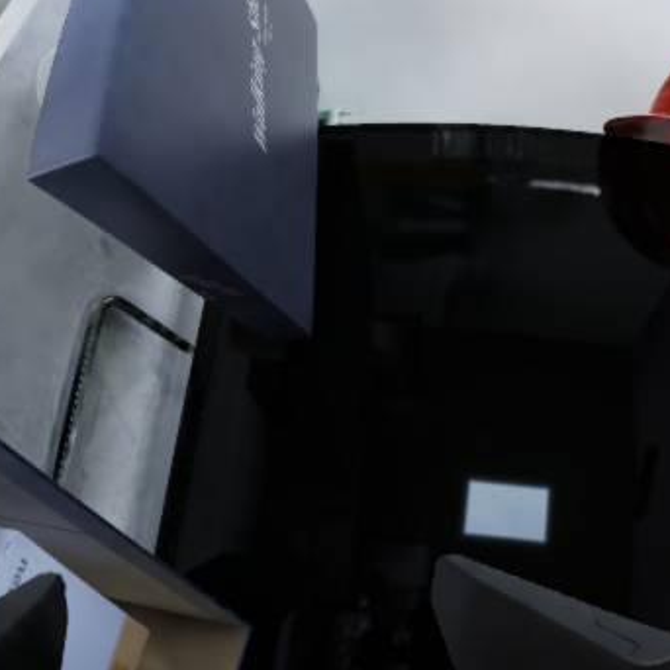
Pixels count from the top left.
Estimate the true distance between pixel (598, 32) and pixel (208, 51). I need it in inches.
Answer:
34.3 in
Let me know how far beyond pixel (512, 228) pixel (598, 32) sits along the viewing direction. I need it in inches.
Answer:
15.3 in
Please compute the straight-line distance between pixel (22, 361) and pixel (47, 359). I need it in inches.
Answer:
1.0 in
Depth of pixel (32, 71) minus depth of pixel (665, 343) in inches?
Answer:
-3.2 in
